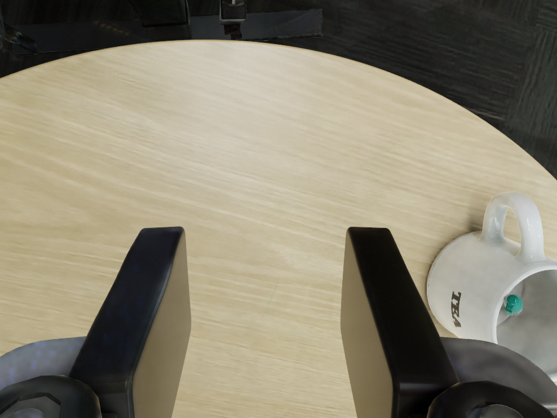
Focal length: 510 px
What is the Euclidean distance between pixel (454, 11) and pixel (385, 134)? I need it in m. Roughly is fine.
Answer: Roughly 0.90 m
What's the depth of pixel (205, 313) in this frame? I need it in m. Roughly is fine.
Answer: Roughly 0.45 m
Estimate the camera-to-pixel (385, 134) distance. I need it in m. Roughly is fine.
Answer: Roughly 0.45 m
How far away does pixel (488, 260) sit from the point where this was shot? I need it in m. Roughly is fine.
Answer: Roughly 0.41 m
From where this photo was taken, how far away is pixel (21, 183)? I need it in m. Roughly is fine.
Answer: Roughly 0.42 m
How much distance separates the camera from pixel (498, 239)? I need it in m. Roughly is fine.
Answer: Roughly 0.43 m
